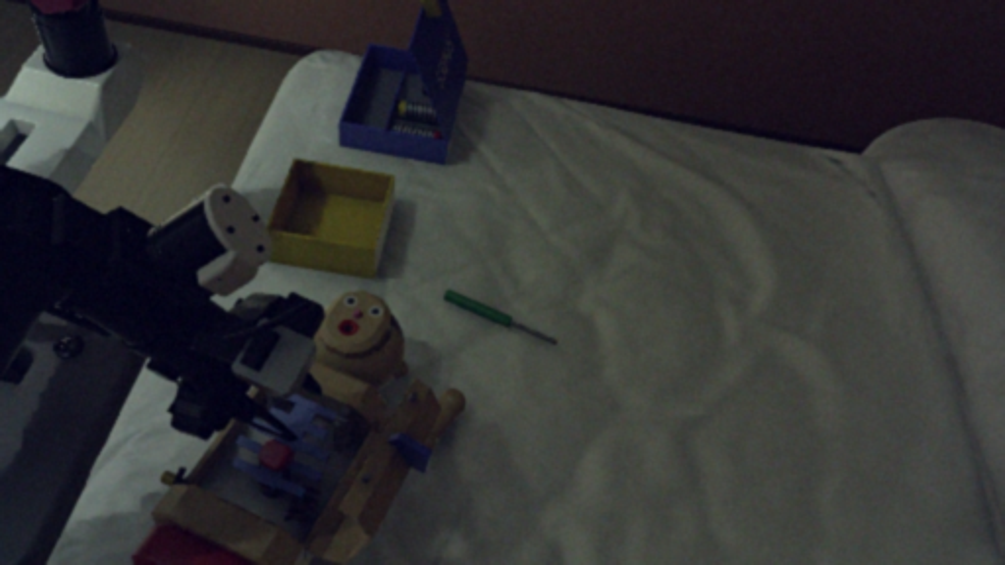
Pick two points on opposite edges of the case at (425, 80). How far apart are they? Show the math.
Real size ≈ 16.0 cm
Opposite edges: (361, 66), (463, 89)
Size in pixels = √((463 - 361)² + (89 - 66)²) = 105 px
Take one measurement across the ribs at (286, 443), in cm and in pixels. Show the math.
Real size ≈ 8.4 cm
Opposite edges: (266, 484), (308, 400)
Size in pixels = √((308 - 266)² + (484 - 400)²) = 94 px
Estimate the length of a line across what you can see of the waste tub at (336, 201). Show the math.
Real size ≈ 13.8 cm
Opposite edges: (272, 208), (388, 228)
Size in pixels = √((388 - 272)² + (228 - 208)²) = 118 px
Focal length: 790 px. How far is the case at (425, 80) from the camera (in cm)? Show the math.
Distance from the camera = focal length × real size / size in pixels = 790 × 16.0 / 105 = 120.4 cm
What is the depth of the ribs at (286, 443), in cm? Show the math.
Distance from the camera = focal length × real size / size in pixels = 790 × 8.4 / 94 = 70.6 cm
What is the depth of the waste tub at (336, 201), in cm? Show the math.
Distance from the camera = focal length × real size / size in pixels = 790 × 13.8 / 118 = 92.4 cm
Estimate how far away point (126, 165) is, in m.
1.807
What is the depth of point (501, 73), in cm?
213.0
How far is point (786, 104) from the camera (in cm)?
210.2
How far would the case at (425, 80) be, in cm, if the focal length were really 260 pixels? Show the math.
Distance from the camera = focal length × real size / size in pixels = 260 × 16.0 / 105 = 39.6 cm
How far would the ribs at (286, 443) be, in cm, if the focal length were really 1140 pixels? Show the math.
Distance from the camera = focal length × real size / size in pixels = 1140 × 8.4 / 94 = 101.9 cm
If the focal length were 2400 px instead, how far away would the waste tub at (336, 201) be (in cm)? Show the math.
Distance from the camera = focal length × real size / size in pixels = 2400 × 13.8 / 118 = 280.7 cm
